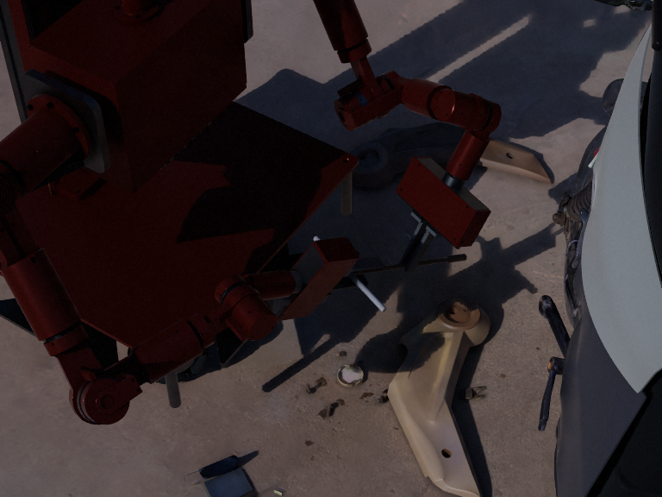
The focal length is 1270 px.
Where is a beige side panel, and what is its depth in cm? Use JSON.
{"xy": [427, 386], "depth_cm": 225.5}
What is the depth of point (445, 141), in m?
2.676
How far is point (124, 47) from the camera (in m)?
1.878
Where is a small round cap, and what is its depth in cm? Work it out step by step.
Location: (348, 371)
Edges: (337, 375), (363, 375)
Apparent span = 363 - 337 = 26 px
True span ≈ 4.8 cm
Distance = focal length * true span / apparent span = 1270 * 4.8 / 26 = 234.5 cm
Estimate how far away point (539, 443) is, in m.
2.216
